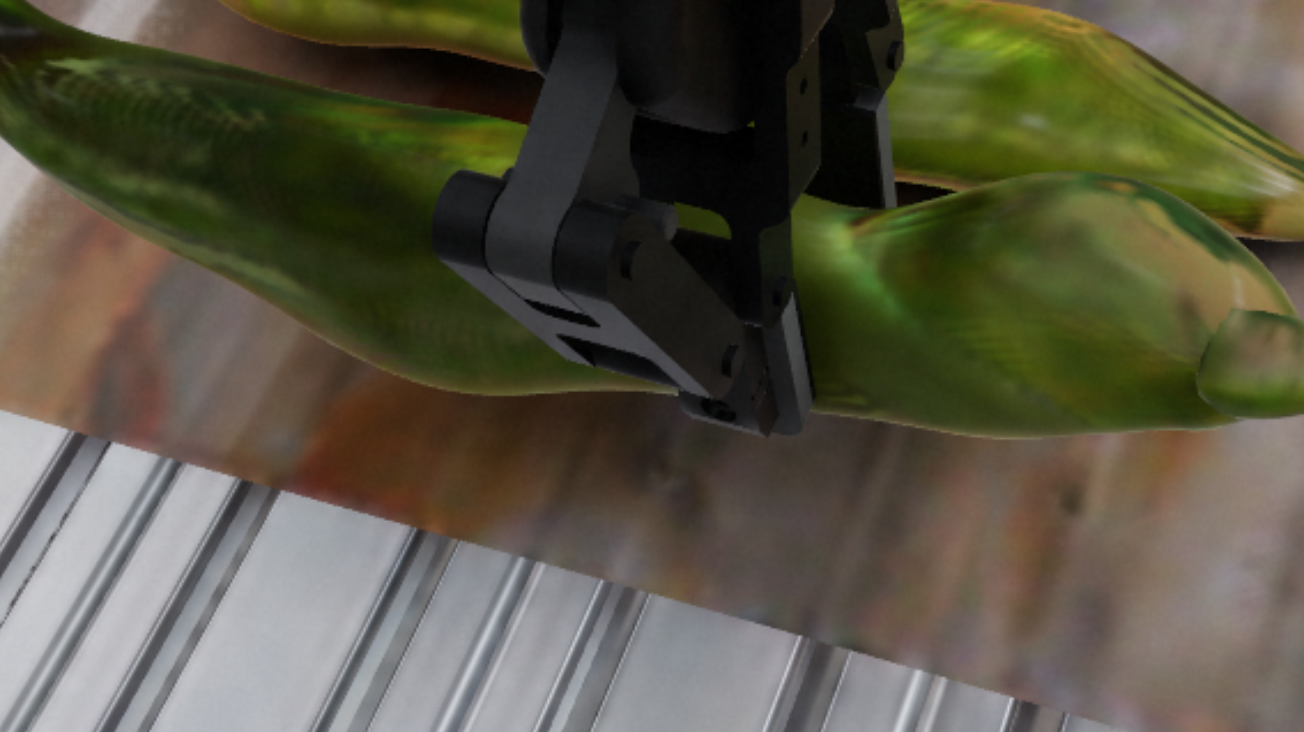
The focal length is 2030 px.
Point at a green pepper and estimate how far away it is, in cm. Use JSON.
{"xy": [1128, 275], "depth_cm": 29.9}
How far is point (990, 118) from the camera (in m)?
0.38
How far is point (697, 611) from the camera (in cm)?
36.9
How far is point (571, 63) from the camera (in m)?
0.25
